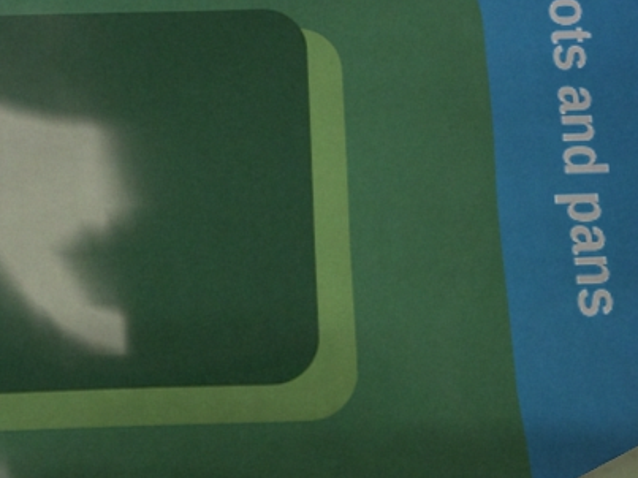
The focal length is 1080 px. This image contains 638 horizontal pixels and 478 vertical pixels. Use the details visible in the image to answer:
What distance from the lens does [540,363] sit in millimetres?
91

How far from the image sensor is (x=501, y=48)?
9.7cm

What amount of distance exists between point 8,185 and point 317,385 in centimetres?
3.2

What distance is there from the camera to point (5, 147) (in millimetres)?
94

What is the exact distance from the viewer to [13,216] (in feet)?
0.303

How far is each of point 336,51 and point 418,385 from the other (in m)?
0.031

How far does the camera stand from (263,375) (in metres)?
0.090

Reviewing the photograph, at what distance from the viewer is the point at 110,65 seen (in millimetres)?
96

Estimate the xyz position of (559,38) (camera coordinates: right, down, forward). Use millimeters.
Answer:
(22, -18, 98)

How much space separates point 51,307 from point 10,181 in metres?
0.012

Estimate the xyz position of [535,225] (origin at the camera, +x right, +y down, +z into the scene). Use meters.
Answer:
(0.019, -0.001, 0.094)

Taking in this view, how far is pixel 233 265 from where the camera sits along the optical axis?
0.302 feet

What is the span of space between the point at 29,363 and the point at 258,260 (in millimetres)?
21

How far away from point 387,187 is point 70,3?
33 millimetres

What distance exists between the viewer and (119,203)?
9.3 cm

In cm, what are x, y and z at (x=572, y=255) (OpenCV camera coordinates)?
(2.2, 0.1, 9.3)

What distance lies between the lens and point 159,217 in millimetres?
93
